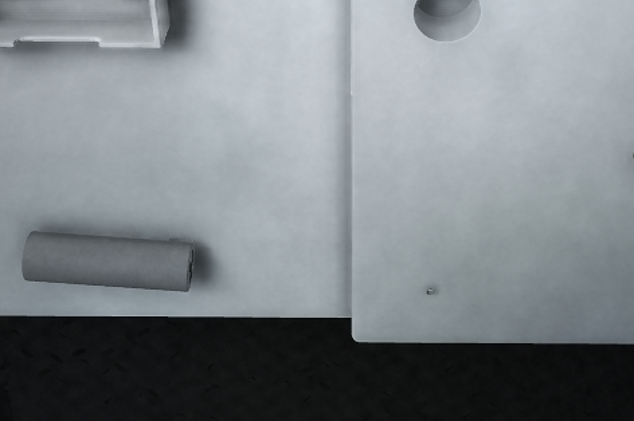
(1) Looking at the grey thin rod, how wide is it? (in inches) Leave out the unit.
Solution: 0.6
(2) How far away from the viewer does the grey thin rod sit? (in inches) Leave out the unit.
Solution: 11.4
